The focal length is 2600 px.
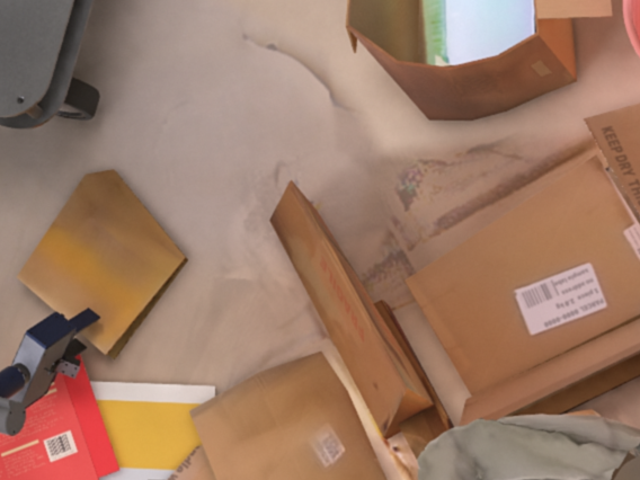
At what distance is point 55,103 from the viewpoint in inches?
162.80

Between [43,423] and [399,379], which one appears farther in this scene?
[43,423]

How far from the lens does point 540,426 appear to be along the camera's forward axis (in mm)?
3691

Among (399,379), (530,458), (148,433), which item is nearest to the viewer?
(530,458)

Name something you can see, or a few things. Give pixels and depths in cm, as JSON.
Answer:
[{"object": "flat brown carton", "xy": [285, 471], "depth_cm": 419.7}, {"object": "small brown carton", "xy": [113, 278], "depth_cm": 431.4}]

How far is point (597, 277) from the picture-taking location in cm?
411.8

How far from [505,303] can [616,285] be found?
180 mm

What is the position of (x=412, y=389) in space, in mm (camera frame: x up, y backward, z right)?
(-232, -4039, 145)

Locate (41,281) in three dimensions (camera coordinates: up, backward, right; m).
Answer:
(-0.068, -4.328, -0.464)

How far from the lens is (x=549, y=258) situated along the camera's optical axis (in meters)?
4.14

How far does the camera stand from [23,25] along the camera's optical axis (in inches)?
160.74

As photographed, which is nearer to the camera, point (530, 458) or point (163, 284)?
point (530, 458)

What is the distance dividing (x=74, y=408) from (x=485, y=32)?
915 mm

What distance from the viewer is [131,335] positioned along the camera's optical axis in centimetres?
431.9

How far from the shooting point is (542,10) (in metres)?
4.00

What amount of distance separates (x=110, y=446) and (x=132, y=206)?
1.326 feet

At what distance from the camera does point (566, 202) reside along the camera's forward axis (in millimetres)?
4142

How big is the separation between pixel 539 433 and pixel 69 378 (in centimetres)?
96.0
